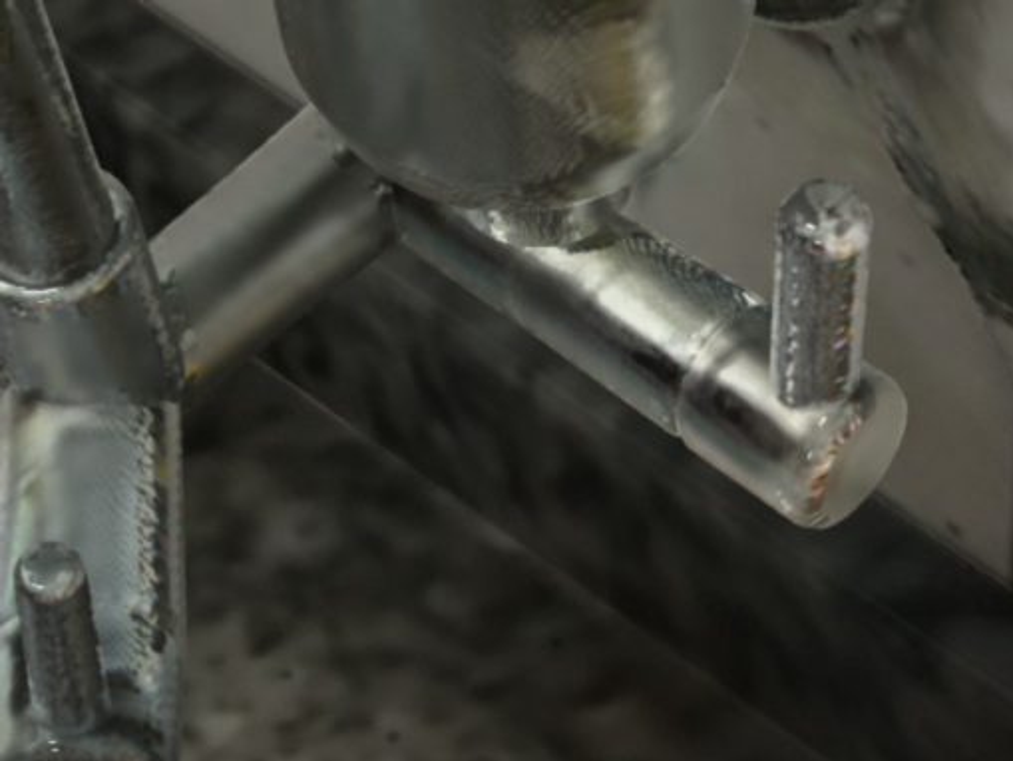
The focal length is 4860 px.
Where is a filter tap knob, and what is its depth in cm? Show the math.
Position in the image: (805, 371)
Edge pixels: (742, 310), (905, 400)
Span in pixels = √((905 - 742)² + (400 - 310)²) = 186 px
True span ≈ 2.4 cm
Distance = focal length × true span / span in pixels = 4860 × 2.4 / 186 = 62.7 cm
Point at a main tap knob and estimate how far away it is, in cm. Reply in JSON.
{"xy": [60, 738], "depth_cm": 58.8}
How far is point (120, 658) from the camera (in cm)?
59.6
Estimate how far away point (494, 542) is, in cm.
83.6
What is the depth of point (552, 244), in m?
0.627
